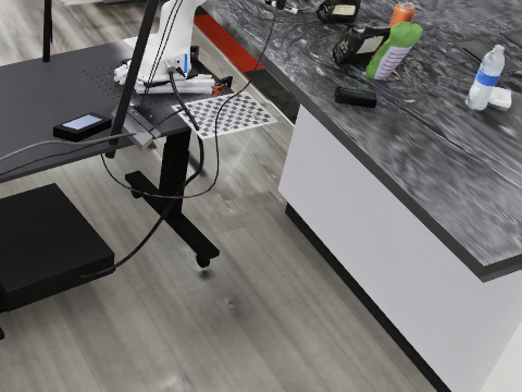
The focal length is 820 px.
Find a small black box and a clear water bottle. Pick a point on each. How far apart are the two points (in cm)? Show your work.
Small black box: pixel (359, 99), depth ~ 244.7 cm
Clear water bottle: pixel (489, 78), depth ~ 245.7 cm
Offset across the image ~ 39.7 cm
Depth offset = 245.7 - 244.7 = 1.0 cm
Straight-line distance = sqrt(offset across the image**2 + depth offset**2) = sqrt(39.7**2 + 1.0**2) = 39.7 cm
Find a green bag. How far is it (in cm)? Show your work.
Pixel: (381, 71)
Opposite edges: (369, 77), (412, 24)
Span in the image = sqrt((412 - 369)**2 + (77 - 24)**2) = 68 px
Actual span ~ 20.5 cm
Depth = focal length * actual span / span in the image = 820 * 20.5 / 68 = 247.2 cm
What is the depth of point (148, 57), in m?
2.73
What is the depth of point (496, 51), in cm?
242.4
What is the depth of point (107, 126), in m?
2.59
